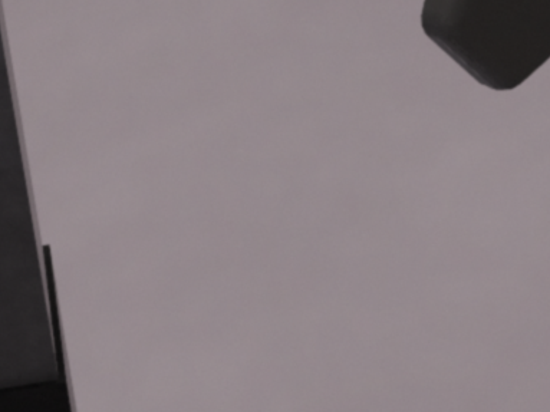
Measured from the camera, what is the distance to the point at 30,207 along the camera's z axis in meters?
0.96

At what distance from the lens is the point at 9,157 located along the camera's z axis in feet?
3.07

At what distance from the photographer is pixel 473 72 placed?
0.29 metres

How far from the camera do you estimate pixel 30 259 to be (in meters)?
0.96
